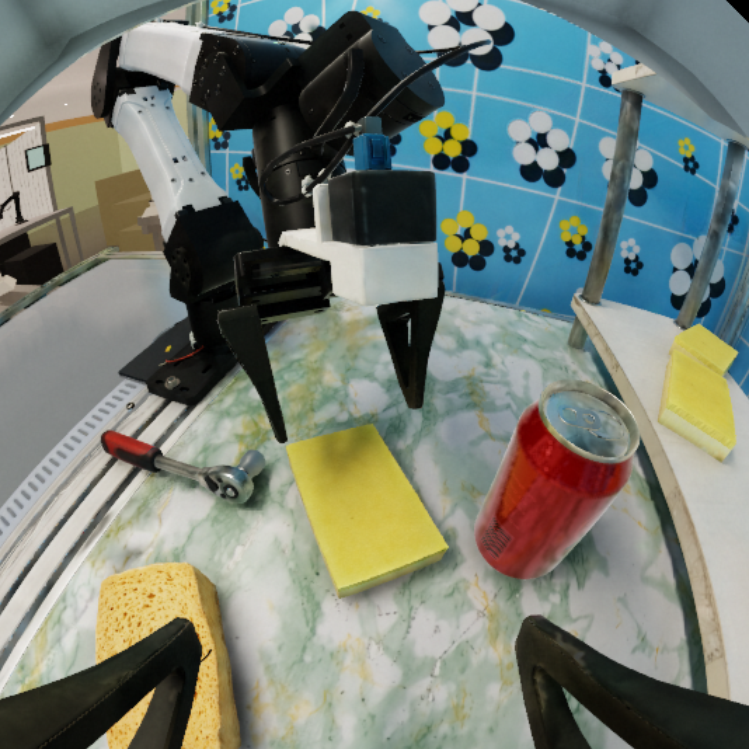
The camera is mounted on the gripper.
the yellow cleaning sponge at (697, 415) lateral offset from jaws	Right: 0.248 metres
the ratchet wrench at (125, 450) side relative to gripper (left/right)	Left
range to the red soda can at (522, 504) from gripper tips	0.113 metres
the point at (696, 365) left-right offset from the jaws	Right: 0.316 metres
Fingers up or down in cam image for the yellow cleaning sponge at (697, 415)	Up
the point at (183, 42) left or right of hand	Left
